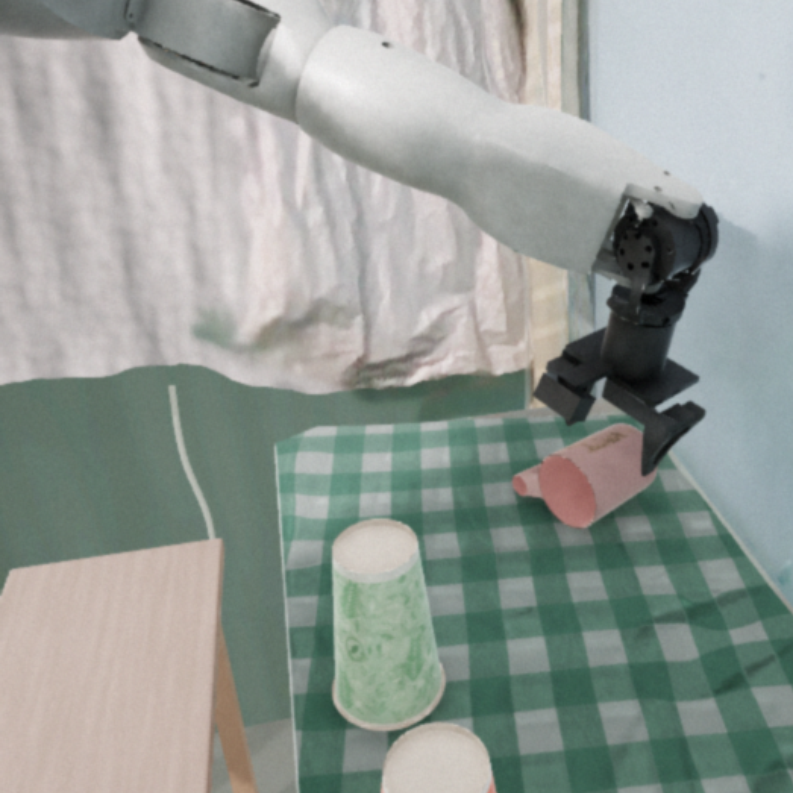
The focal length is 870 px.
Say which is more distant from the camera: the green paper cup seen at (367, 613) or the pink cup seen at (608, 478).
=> pink cup
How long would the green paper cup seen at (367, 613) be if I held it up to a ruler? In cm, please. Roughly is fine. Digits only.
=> 15
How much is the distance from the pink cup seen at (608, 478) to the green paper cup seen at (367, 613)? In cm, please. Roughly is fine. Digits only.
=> 30
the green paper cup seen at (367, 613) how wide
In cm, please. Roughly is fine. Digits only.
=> 7
